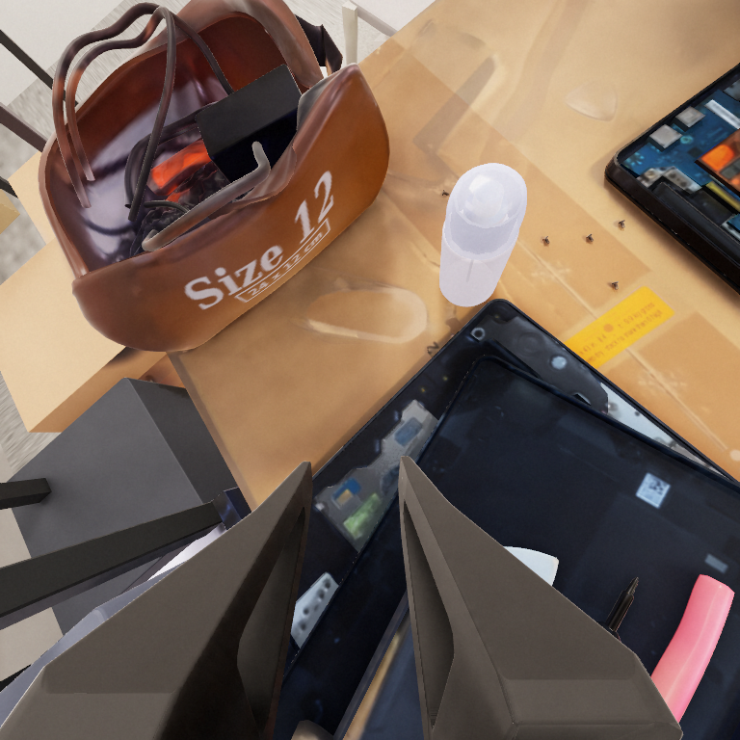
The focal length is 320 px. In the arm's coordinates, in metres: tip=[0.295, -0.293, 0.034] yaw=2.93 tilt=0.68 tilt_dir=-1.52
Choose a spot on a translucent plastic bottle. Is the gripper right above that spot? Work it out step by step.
Translucent plastic bottle: pixel (474, 278)
Where the gripper would land: (390, 453)
Gap right in the image ~ 0.055 m
Gap up in the image ~ 0.105 m
Image right, in the arm's axes = (cos(yaw), sin(yaw)) = (cos(2.93), sin(2.93)) = (-0.978, 0.210)
Image up, in the arm's axes = (-sin(yaw), cos(yaw)) = (-0.210, -0.978)
Move = gap right * image right + gap up * image up = 0.055 * (-0.978, 0.210) + 0.105 * (-0.210, -0.978) = (-0.076, -0.091) m
Goal = tip + move = (0.295, -0.293) + (-0.076, -0.091) = (0.219, -0.384) m
Distance to move = sqrt((-0.076)**2 + (-0.091)**2) = 0.119 m
Lined up (within 0.02 m)? 0.119 >= 0.02, so no
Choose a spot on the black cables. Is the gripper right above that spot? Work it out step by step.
Black cables: pixel (145, 149)
Where the gripper would land: (390, 453)
Gap right in the image ~ -0.168 m
Gap up in the image ~ 0.209 m
Image right, in the arm's axes = (cos(yaw), sin(yaw)) = (cos(2.93), sin(2.93)) = (-0.978, 0.210)
Image up, in the arm's axes = (-sin(yaw), cos(yaw)) = (-0.210, -0.978)
Move = gap right * image right + gap up * image up = -0.168 * (-0.978, 0.210) + 0.209 * (-0.210, -0.978) = (0.120, -0.240) m
Goal = tip + move = (0.295, -0.293) + (0.120, -0.240) = (0.415, -0.533) m
Distance to move = sqrt(0.120**2 + (-0.240)**2) = 0.268 m
Lined up (within 0.02 m)? 0.268 >= 0.02, so no
